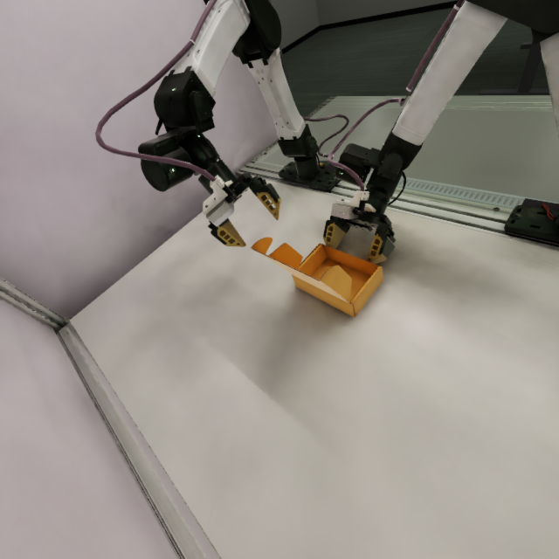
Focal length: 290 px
Estimate depth: the orange cardboard box seen at (358, 279).
Options: 89.1 cm | 59.0 cm
Answer: 59.0 cm
Estimate depth: pixel (459, 315).
Options: 23.5 cm | 48.6 cm
Answer: 48.6 cm
Estimate depth: pixel (48, 296).
Options: 24.0 cm | 77.7 cm | 13.3 cm | 43.2 cm
Answer: 77.7 cm
Estimate depth: pixel (43, 535).
Options: 27.3 cm | 18.8 cm
Answer: 27.3 cm
Estimate depth: pixel (217, 483).
Options: 271.7 cm | 42.7 cm | 79.1 cm | 146.6 cm
Answer: 42.7 cm
Estimate depth: pixel (109, 406).
Options: 84.3 cm | 40.9 cm | 58.7 cm
Answer: 58.7 cm
Distance of pixel (74, 94) from the lens?
Options: 66.4 cm | 132.4 cm
Answer: 66.4 cm
How far from the camera would you say pixel (76, 541) is?
Options: 29.7 cm | 17.0 cm | 90.7 cm | 51.9 cm
Answer: 29.7 cm
